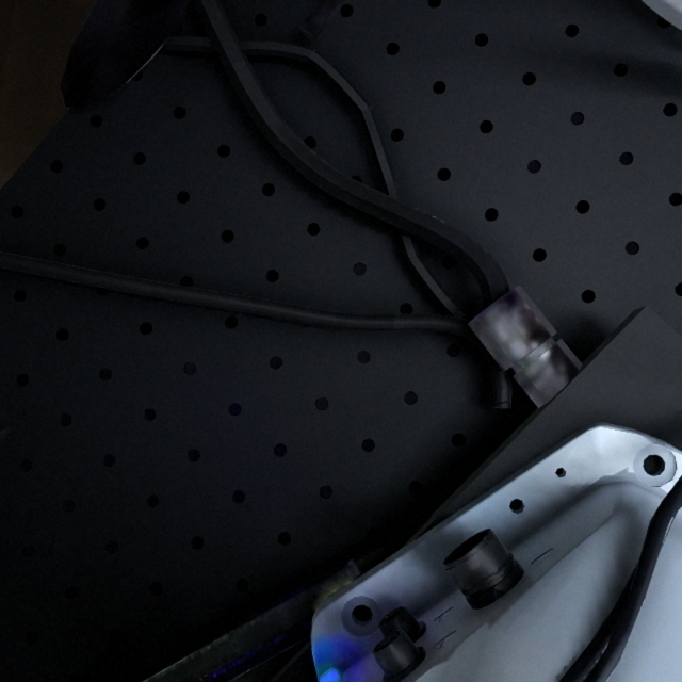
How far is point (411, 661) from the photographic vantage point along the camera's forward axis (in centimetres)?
28.4

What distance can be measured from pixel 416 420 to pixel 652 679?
0.17 m

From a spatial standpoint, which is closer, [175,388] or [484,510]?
[484,510]

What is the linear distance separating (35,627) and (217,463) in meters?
0.12

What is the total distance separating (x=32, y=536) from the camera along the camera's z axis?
16.51 inches

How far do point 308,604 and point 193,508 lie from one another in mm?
78

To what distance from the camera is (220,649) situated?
0.38m

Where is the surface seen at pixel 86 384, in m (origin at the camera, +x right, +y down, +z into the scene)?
(-0.127, 0.021, 0.420)

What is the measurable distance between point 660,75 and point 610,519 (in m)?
0.22

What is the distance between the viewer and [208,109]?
0.42 meters

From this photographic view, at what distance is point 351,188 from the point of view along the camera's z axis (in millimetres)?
388

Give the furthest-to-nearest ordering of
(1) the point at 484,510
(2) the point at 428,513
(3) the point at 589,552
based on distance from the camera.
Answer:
(2) the point at 428,513, (1) the point at 484,510, (3) the point at 589,552

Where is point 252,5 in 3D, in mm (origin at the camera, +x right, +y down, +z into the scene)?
(-44, -167, 419)

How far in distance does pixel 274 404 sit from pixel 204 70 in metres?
0.17

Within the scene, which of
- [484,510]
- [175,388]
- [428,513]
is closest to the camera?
[484,510]

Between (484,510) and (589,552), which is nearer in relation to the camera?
(589,552)

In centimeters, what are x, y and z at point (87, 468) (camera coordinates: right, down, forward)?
(-12.6, 6.3, 41.8)

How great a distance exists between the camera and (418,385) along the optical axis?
0.40 metres

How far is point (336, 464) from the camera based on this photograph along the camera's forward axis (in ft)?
1.33

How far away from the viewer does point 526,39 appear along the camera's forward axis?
0.41 metres

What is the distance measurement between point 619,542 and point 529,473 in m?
0.06

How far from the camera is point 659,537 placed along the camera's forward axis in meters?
0.27
